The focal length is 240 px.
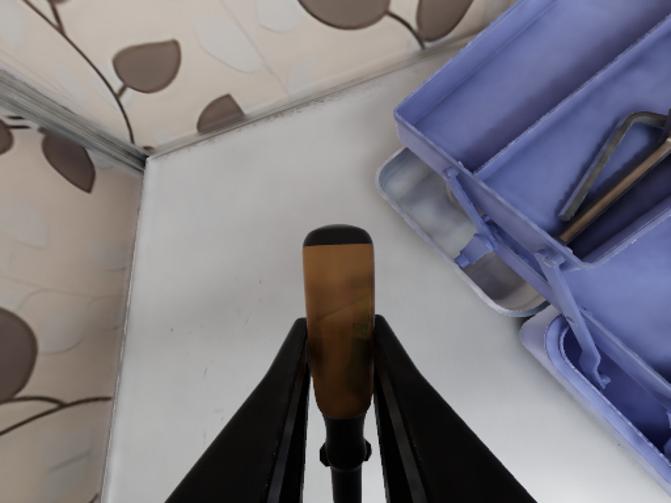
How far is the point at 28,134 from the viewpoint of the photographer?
33.5cm

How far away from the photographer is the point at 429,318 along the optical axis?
22.8 centimetres

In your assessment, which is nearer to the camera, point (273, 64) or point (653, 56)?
point (653, 56)

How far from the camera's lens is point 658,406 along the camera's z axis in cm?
16.9

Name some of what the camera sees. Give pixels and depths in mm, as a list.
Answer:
- hex key (613, 140): 117 mm

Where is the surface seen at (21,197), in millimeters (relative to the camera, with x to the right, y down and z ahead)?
(-415, -72, 319)

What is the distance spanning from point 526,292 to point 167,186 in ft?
1.57

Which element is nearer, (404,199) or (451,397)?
(451,397)

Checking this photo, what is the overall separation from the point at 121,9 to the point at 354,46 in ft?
0.83

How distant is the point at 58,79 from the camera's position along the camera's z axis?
1.037ft

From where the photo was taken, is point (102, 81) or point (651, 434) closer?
point (651, 434)

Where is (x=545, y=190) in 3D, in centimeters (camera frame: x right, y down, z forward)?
(11.0, -3.2, 12.6)

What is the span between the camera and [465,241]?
9.09 inches

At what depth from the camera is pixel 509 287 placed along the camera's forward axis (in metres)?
0.21

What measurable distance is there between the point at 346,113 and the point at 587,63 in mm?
227

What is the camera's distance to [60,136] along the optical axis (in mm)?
367

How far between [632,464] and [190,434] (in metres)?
0.39

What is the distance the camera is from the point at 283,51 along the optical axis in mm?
304
